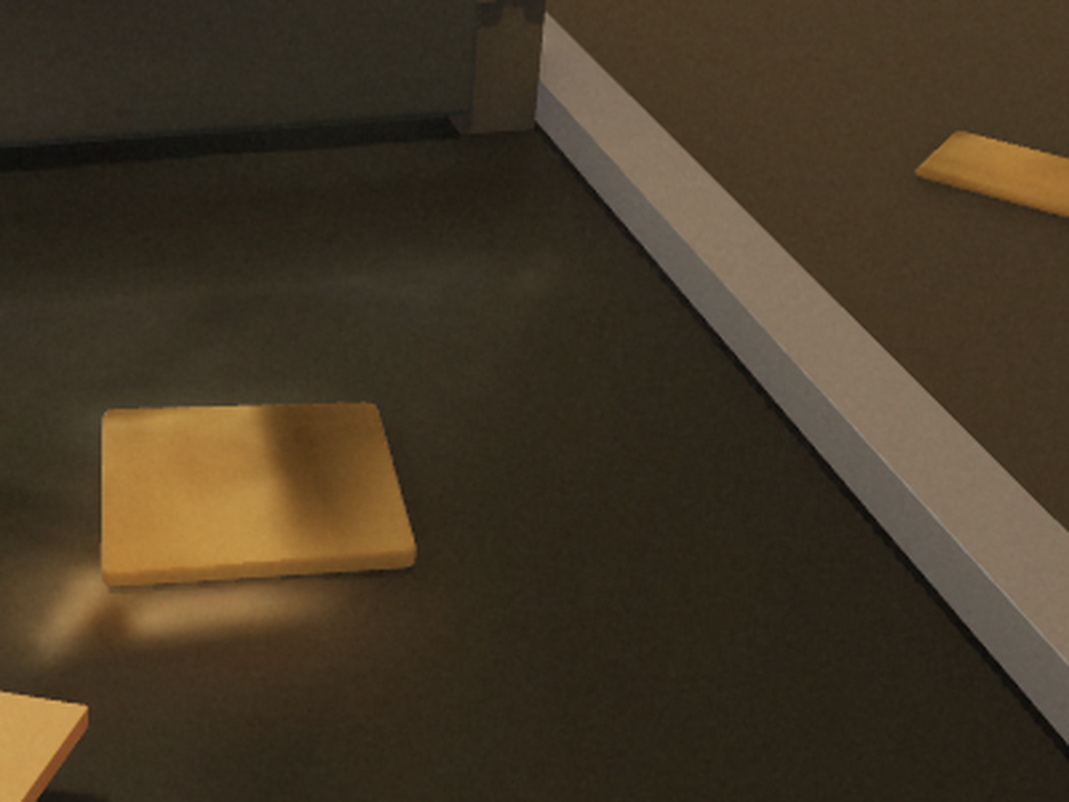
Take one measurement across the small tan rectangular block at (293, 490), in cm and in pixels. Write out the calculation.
Actual size: about 5.0 cm
Endpoints: (101, 498), (399, 486)
Size in pixels = sqrt((399 - 101)^2 + (498 - 486)^2) = 298 px
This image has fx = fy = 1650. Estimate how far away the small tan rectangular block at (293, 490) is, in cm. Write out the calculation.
Depth = focal length * actual size / size in pixels = 1650 * 5.0 / 298 = 27.7 cm
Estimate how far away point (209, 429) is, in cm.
29.7
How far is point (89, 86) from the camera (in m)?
0.385
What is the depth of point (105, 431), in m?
0.295
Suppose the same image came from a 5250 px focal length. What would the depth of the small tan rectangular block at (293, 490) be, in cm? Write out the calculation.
Depth = focal length * actual size / size in pixels = 5250 * 5.0 / 298 = 88.1 cm
